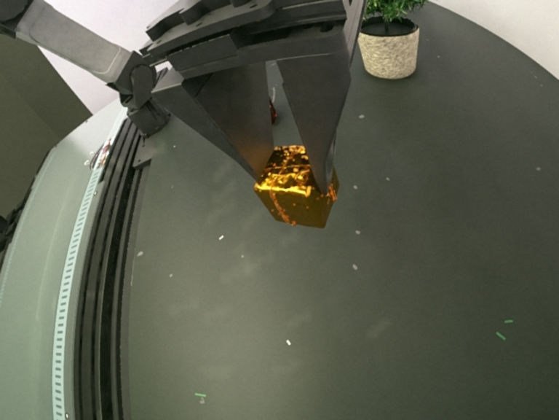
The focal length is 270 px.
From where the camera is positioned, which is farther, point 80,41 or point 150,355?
point 80,41

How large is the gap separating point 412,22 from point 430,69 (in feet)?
0.250

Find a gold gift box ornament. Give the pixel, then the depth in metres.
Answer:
[292, 173], 0.129 metres

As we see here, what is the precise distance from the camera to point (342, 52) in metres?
0.061

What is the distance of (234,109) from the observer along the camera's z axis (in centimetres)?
11.4

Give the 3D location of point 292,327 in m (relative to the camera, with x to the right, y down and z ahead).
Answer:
(0.011, 0.092, 0.194)

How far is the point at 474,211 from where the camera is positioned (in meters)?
0.193

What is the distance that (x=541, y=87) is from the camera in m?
0.230

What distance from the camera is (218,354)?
0.649ft

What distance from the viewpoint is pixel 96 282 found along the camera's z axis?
11.05 inches

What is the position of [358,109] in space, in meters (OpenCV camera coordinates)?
(0.097, -0.123, 0.302)

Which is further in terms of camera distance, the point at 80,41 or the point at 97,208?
the point at 97,208

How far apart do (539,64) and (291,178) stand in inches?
20.83

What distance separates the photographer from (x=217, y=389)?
0.180 m

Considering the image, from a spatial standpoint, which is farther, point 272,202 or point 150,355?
point 150,355

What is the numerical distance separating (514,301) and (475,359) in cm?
5.6

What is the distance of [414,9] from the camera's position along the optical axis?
0.448 meters

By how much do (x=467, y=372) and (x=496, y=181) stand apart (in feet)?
0.578
